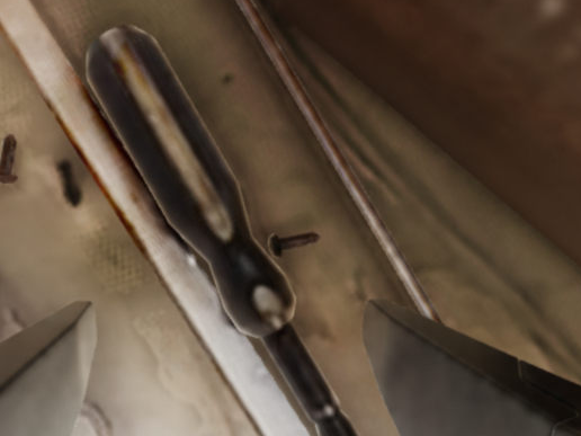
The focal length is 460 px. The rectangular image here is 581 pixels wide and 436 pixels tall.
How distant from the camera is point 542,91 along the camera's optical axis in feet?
0.350

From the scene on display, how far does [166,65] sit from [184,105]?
0.012m

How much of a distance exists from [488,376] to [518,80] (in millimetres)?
66

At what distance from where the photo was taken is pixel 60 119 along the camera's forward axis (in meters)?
0.128

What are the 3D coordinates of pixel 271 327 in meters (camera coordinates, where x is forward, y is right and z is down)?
(0.119, -0.006, 0.028)

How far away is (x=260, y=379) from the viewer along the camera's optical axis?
0.132 m

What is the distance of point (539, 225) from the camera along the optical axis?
14.8 centimetres

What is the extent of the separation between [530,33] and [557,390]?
0.065 m

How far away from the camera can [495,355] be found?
0.081 metres

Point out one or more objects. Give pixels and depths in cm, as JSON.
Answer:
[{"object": "black screwdriver", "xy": [153, 128], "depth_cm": 11.3}, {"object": "long screwdriver", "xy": [257, 19], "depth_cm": 13.0}]

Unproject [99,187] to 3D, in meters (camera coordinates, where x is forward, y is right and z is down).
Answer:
(0.128, -0.057, -0.009)

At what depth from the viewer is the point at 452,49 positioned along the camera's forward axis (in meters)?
0.113

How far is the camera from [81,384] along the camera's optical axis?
0.087m

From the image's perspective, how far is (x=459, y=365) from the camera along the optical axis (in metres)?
0.077
